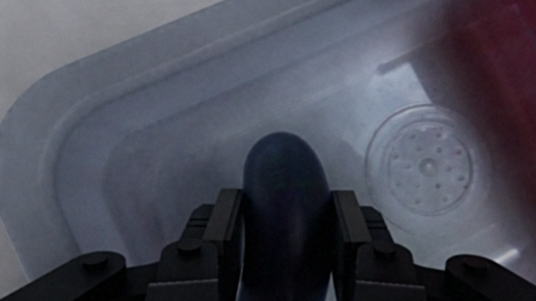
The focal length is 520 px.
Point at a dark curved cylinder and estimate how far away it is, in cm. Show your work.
Pixel: (298, 215)
Endpoints: (244, 236), (332, 244)
Apparent size = sqrt((332 - 244)^2 + (244 - 236)^2) = 88 px
Physical size ≈ 2.4 cm
Distance = focal length * physical size / apparent size = 520 * 2.4 / 88 = 14.2 cm
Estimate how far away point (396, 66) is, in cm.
24.8
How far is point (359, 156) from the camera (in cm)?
24.0
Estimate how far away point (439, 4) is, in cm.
24.5
